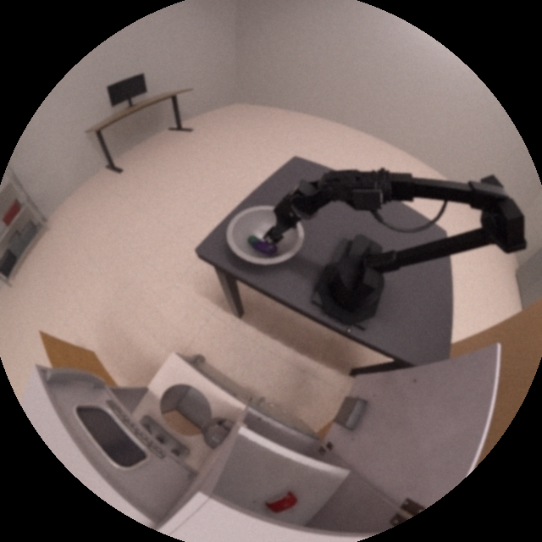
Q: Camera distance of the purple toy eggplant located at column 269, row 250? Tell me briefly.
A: 45.1cm or so.
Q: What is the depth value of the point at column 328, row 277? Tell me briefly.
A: Somewhere near 42.8cm.
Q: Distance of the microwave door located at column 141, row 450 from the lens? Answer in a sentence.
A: I'd say 15.2cm.
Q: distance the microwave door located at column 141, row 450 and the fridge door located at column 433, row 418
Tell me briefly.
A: Around 43.3cm, point to point.
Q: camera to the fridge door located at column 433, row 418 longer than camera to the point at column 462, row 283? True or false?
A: false
